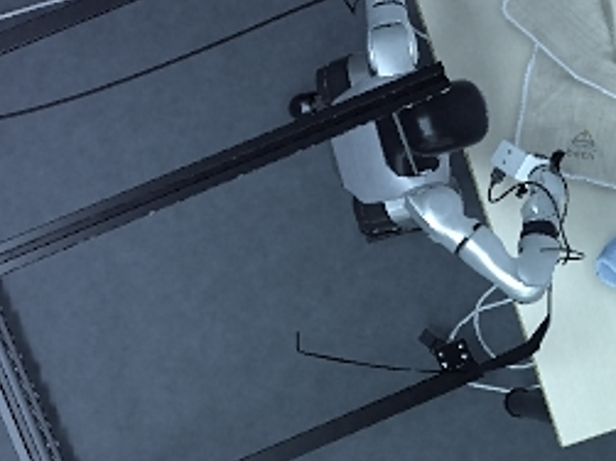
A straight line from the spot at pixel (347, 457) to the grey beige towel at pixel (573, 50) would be 3.8 ft long.
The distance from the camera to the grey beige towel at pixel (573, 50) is 14.4 ft.
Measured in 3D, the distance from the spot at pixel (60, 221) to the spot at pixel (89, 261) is 6.0 ft.
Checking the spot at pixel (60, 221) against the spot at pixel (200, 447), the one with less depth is the spot at pixel (60, 221).
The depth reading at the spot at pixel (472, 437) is 16.9 ft.
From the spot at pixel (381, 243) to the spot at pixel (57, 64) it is 2.5 ft.
